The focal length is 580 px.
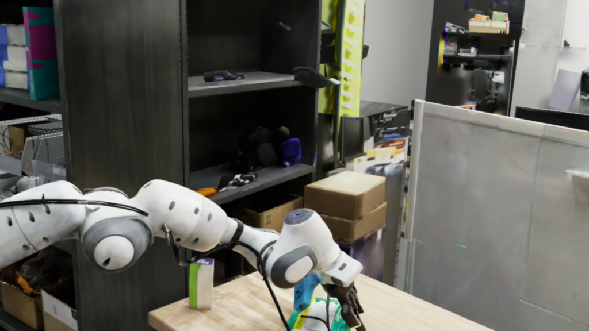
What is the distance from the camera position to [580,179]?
1.965m

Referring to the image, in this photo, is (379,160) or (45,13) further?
(379,160)

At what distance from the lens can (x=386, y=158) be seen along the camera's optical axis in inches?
111.57

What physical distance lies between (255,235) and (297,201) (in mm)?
999

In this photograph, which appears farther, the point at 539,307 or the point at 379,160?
the point at 379,160

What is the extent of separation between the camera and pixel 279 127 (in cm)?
242.7

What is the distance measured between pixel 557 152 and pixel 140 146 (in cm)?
141.1

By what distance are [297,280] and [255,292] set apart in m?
0.376

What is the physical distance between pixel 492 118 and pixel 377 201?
57.9cm

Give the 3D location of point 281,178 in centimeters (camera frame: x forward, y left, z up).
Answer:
(220.3, 4.9, -4.9)

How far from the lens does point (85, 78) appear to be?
1.459 metres

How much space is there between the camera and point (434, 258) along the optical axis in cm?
254.9

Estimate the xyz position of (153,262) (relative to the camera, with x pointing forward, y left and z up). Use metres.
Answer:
(1.757, 0.429, -0.297)

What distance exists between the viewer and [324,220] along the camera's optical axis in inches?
90.96

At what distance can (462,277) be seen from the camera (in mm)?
2437

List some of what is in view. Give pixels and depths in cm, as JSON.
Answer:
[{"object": "cardboard boxes", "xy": [349, 197], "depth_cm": 224.8}, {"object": "green box", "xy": [197, 287], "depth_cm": 147.4}]

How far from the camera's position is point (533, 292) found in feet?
7.116

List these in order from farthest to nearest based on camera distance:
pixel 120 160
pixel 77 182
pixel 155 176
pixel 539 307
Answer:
pixel 539 307 > pixel 155 176 > pixel 120 160 > pixel 77 182
